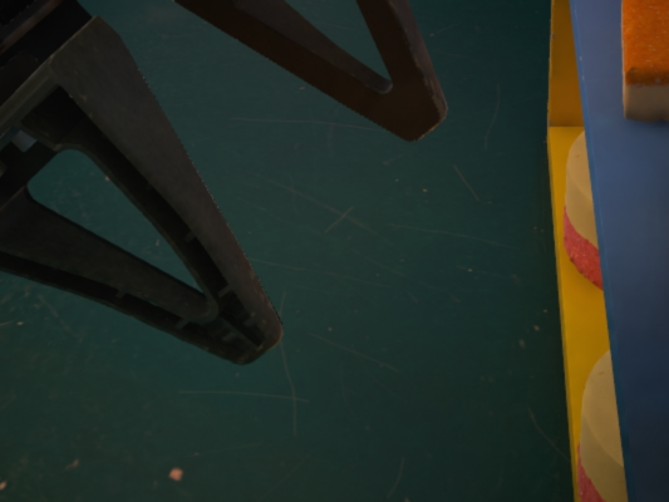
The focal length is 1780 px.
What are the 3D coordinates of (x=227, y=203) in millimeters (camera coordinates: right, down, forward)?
(-48, -21, 797)

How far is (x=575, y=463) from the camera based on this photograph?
62.1 centimetres

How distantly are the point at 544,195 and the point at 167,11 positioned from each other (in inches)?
10.59

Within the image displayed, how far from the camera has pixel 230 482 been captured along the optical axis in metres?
0.641

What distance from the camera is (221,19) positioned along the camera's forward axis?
1.461ft

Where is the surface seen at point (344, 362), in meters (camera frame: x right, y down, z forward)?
(0.004, 0.043, 0.697)

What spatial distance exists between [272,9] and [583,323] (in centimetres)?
27.9

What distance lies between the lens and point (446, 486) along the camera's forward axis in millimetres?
635

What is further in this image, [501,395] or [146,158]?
[501,395]

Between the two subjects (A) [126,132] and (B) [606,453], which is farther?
(B) [606,453]

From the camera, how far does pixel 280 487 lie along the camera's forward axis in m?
0.638

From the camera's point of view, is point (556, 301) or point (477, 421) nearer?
point (477, 421)

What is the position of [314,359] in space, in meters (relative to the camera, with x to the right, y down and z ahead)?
(-0.008, 0.043, 0.699)

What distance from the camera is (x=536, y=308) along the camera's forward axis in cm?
72.2

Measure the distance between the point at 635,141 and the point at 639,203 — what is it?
0.036 metres

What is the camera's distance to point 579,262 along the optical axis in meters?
0.712

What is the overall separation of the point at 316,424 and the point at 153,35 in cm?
33.6

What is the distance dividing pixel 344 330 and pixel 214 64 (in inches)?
9.44

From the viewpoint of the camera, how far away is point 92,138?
1.103 feet

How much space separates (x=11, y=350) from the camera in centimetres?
71.2

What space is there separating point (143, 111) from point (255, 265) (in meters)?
0.418

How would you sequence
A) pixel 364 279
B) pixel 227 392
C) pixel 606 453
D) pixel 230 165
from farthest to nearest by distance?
pixel 230 165
pixel 364 279
pixel 227 392
pixel 606 453

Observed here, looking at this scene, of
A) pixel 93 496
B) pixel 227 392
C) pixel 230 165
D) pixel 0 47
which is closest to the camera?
pixel 0 47
